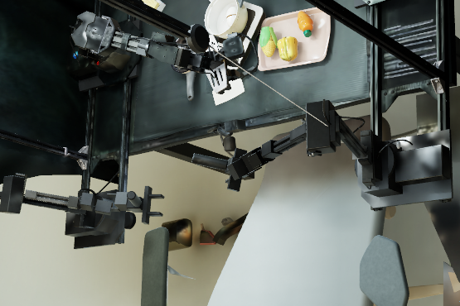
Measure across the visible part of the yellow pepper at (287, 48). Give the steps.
Actual span ≈ 6.0 cm
Endpoints: (287, 37), (287, 60)
Apparent span = 60 - 37 = 23 px
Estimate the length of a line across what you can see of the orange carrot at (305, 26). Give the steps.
Actual span ≈ 6.3 cm
Endpoints: (305, 13), (305, 37)
Apparent span = 37 - 13 = 24 px
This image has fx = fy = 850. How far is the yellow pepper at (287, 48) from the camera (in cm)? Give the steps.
Distance from the camera = focal length × actual span / apparent span = 850 × 6.0 / 23 = 221.7 cm
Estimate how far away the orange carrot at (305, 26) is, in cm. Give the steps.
Distance from the camera = focal length × actual span / apparent span = 850 × 6.3 / 24 = 223.1 cm
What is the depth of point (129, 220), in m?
2.48
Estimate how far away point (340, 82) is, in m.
2.10
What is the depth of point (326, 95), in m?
2.12
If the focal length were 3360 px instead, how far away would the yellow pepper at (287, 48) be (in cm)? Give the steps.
Distance from the camera = focal length × actual span / apparent span = 3360 × 6.0 / 23 = 876.5 cm
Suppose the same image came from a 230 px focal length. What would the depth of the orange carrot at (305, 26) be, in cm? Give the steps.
Distance from the camera = focal length × actual span / apparent span = 230 × 6.3 / 24 = 60.4 cm
